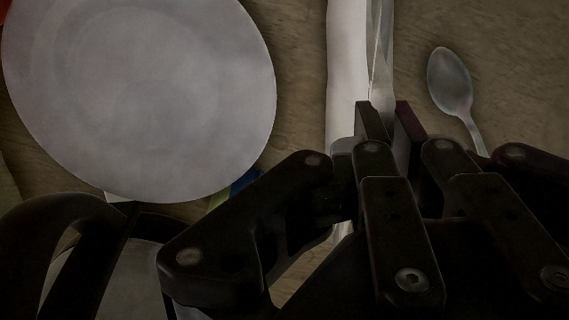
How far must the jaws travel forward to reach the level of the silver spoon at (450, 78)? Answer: About 11.1 cm, forward only.
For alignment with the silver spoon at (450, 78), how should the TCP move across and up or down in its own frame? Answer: It's 6.9 cm to the right and 2.2 cm down.
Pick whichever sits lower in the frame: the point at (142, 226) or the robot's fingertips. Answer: The point at (142, 226) is lower in the frame.
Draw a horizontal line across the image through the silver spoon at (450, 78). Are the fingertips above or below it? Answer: In the image, the fingertips are below the silver spoon at (450, 78).
